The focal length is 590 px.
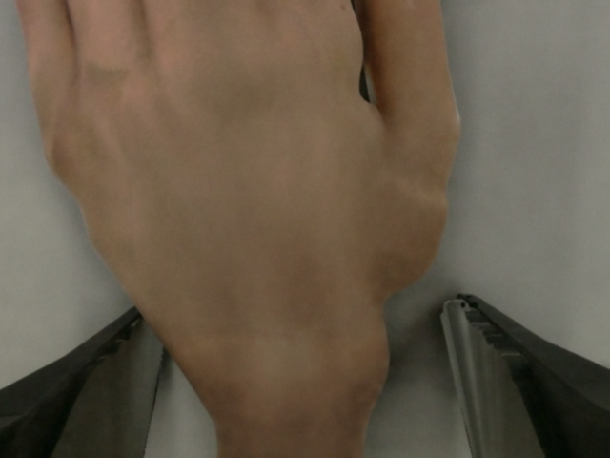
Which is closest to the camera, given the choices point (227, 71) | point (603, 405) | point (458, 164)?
point (603, 405)

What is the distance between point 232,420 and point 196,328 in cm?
2.3

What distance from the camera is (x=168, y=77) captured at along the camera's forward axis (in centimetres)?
10.6

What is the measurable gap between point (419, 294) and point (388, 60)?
0.06 metres

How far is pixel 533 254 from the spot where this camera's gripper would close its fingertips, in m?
0.06

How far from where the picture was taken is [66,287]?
0.16 m

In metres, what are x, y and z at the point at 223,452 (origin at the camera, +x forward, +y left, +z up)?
(0.139, 0.019, -0.053)

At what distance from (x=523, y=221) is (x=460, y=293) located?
0.03 meters

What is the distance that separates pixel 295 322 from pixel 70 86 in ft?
0.22

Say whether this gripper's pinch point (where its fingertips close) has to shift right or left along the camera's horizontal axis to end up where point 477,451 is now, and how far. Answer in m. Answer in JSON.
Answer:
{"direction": "right", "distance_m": 0.038}

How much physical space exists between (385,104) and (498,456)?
0.07 metres

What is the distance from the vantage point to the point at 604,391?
85 millimetres

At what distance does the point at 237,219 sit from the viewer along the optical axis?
11.5 centimetres

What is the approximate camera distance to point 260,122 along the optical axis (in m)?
0.11

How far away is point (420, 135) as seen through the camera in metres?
0.12

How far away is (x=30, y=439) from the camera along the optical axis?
89 mm

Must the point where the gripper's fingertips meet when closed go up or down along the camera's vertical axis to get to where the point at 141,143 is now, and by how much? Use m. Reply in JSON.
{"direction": "up", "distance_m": 0.032}

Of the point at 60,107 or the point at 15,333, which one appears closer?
the point at 60,107

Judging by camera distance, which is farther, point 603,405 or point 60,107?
point 60,107

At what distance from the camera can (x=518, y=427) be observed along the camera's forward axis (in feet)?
0.33

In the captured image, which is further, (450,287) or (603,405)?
(450,287)

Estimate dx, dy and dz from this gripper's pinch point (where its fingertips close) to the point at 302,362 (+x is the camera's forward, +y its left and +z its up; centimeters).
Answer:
(-2.3, 0.1, -1.2)

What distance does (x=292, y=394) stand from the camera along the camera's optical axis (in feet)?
0.41

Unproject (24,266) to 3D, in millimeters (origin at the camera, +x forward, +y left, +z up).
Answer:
(156, 74, -10)

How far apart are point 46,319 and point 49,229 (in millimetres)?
24

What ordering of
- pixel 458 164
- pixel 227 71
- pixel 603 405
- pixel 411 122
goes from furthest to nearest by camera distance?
pixel 458 164 → pixel 411 122 → pixel 227 71 → pixel 603 405

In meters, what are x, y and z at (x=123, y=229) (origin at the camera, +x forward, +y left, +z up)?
(0.121, 0.037, 0.000)
